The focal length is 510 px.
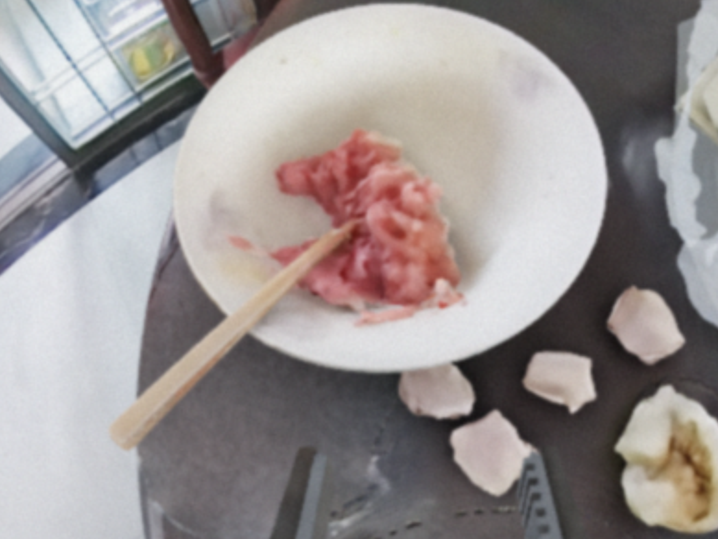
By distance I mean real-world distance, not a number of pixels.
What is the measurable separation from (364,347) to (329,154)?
0.103 meters

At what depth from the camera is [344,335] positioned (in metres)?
0.177

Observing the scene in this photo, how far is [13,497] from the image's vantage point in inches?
37.05

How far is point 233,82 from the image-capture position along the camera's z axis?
8.68 inches

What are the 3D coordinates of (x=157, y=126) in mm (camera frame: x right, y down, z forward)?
(-550, -384, 1263)

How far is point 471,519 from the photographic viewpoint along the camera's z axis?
0.190 m

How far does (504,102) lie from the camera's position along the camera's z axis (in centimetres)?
22.2

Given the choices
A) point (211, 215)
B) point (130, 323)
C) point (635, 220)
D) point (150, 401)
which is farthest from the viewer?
point (130, 323)

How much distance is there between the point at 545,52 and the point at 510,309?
0.193 meters

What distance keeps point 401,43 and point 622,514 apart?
0.244 metres

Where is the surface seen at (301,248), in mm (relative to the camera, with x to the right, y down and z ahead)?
(-26, -10, 226)

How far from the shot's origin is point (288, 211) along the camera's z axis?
237 millimetres

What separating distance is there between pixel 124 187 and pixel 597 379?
1.254 meters

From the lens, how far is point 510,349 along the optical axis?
0.215 metres

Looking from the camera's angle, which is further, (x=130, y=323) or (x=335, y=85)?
(x=130, y=323)

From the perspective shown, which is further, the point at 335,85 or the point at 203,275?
the point at 335,85

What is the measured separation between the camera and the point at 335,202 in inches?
9.20

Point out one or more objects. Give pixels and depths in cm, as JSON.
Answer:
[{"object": "folded dumpling", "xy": [442, 386], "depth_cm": 19.6}, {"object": "red minced meat", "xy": [359, 196], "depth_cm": 22.3}, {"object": "white bowl", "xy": [425, 69], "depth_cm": 23.7}]
